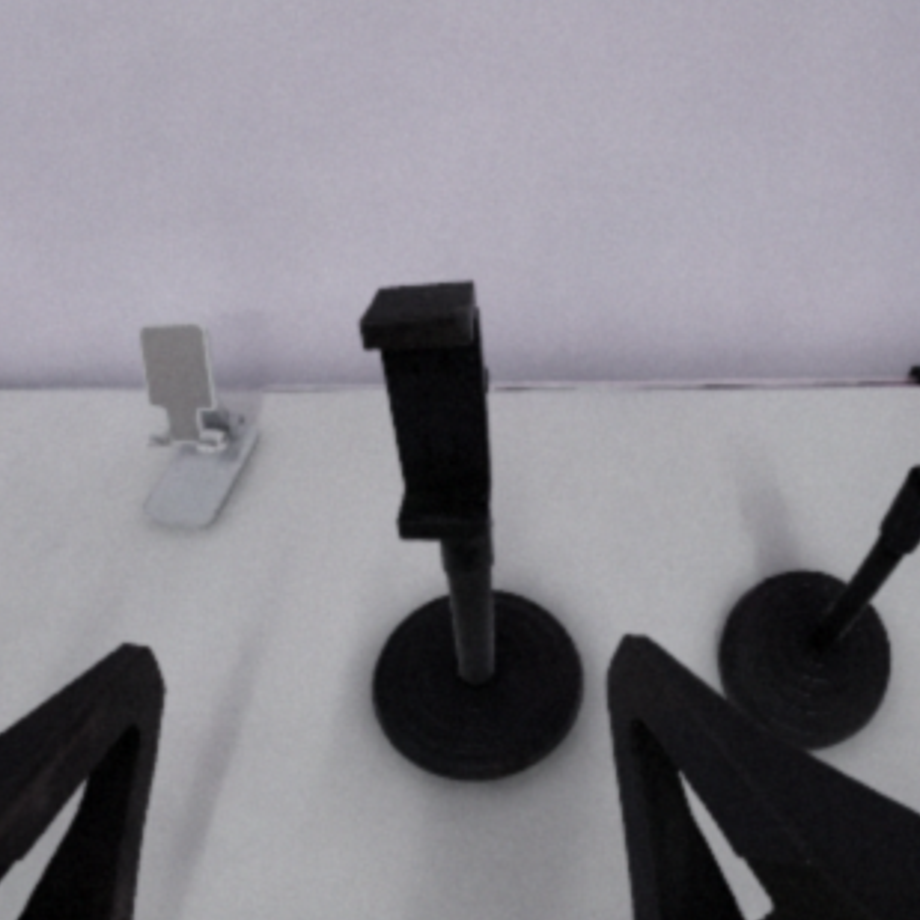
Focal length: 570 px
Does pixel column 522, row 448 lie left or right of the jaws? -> Right
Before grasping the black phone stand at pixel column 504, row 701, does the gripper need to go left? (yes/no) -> No
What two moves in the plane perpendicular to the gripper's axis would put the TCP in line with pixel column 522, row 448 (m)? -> 0.103 meters to the right, then 0.124 meters down
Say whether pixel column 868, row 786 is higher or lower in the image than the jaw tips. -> Lower
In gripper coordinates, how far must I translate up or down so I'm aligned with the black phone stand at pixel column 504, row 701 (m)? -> 0.157 meters down
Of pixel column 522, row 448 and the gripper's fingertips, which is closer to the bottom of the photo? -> The gripper's fingertips
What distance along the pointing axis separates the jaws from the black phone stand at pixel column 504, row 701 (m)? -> 0.101 meters
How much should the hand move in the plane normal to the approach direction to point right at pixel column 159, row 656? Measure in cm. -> 14.3 centimeters to the left, then 19.7 centimeters down
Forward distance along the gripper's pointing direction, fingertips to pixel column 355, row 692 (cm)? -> 12.8 centimeters
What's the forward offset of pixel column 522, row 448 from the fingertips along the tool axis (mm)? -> 299 millimeters
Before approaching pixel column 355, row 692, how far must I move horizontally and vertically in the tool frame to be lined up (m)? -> 0.016 meters to the left, then 0.183 meters down
